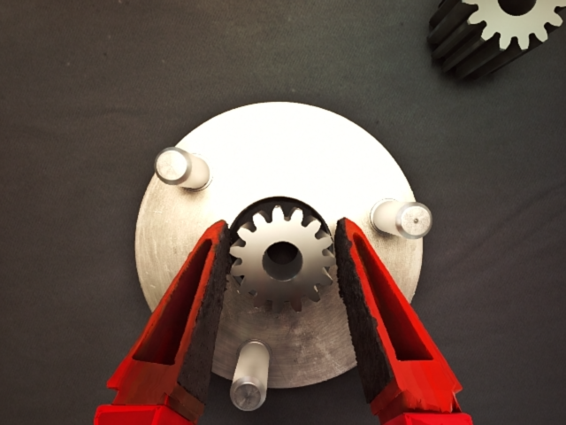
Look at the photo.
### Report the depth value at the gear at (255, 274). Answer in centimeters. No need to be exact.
Roughly 10 centimetres from the viewpoint.

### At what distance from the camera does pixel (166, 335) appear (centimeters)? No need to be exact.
Somewhere near 7 centimetres.

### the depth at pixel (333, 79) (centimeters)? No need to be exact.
About 13 centimetres.

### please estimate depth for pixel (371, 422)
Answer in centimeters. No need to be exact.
Approximately 14 centimetres.

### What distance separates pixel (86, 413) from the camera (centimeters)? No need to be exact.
It's 13 centimetres away.

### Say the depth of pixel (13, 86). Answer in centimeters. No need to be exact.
Pixel (13, 86) sits about 13 centimetres away.

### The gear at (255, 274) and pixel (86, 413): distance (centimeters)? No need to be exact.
It's about 13 centimetres.

